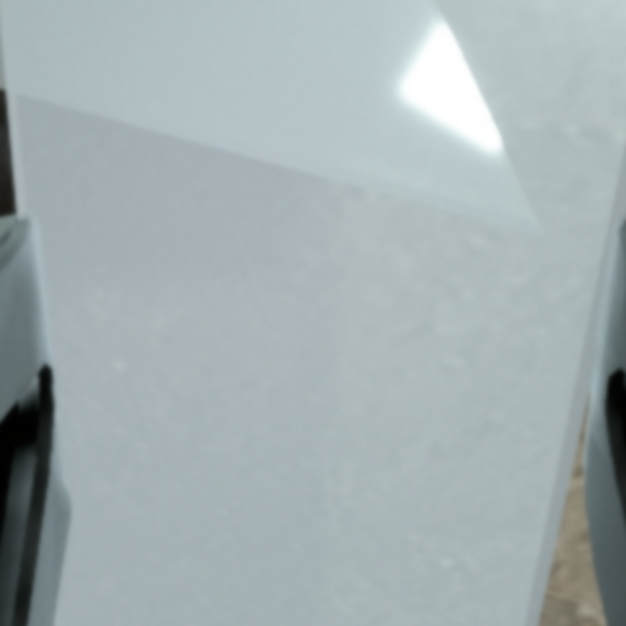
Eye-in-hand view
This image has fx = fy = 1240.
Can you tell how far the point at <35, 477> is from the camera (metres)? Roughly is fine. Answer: About 0.08 m from the camera.
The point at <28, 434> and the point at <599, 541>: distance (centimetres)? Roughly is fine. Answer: Best guess: 4 cm.
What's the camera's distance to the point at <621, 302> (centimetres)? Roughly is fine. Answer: I'd say 9 cm.
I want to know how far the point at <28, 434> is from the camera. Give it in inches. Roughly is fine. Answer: About 4 in from the camera.
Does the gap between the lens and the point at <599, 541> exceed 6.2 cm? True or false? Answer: true
